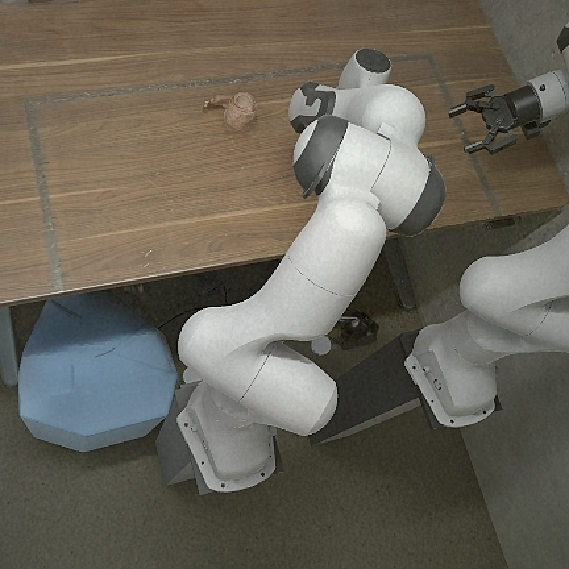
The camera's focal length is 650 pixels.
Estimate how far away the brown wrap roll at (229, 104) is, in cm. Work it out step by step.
Physical size ≈ 10.2 cm
Opposite edges: (216, 94), (251, 121)
Size in pixels = √((251 − 216)² + (121 − 94)²) = 44 px
Distance from the camera = focal length × physical size ÷ size in pixels = 650 × 10.2 ÷ 44 = 150.7 cm
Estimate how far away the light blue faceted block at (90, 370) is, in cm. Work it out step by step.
Physical size ≈ 39.4 cm
Opposite edges: (18, 384), (171, 356)
Size in pixels = √((171 − 18)² + (384 − 356)²) = 156 px
Distance from the camera = focal length × physical size ÷ size in pixels = 650 × 39.4 ÷ 156 = 164.2 cm
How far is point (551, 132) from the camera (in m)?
1.658
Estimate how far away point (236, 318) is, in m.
0.911
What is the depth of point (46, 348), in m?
1.688
